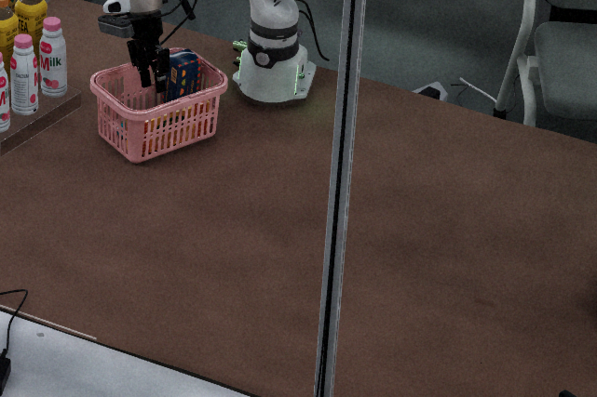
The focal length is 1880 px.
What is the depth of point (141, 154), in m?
4.185
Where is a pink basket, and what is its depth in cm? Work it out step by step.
Location: (133, 77)
Opposite edges: (97, 119), (219, 96)
Size in pixels = sqrt((219 - 97)**2 + (119 - 96)**2) = 124 px
True size ~ 28.1 cm
Depth = focal length * true size / size in pixels = 1880 * 28.1 / 124 = 426.0 cm
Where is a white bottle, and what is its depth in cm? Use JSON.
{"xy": [23, 76], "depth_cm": 422.2}
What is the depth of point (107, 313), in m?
3.744
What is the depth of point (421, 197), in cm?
413.9
